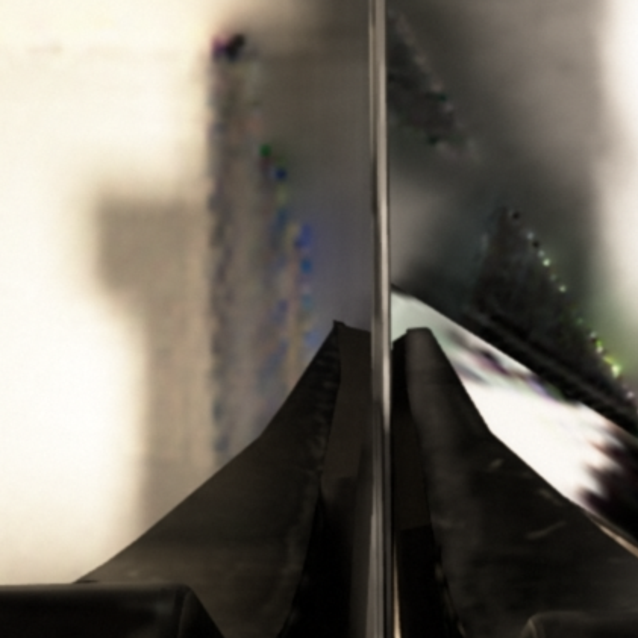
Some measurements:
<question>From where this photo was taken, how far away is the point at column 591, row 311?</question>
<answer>25.8cm</answer>
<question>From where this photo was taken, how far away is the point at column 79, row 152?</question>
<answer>15.6cm</answer>
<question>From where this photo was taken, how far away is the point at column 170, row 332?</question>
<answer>15.8cm</answer>
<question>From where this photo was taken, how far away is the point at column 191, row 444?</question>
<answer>16.0cm</answer>
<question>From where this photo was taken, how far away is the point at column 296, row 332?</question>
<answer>15.8cm</answer>
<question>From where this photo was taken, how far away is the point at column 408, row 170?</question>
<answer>26.0cm</answer>
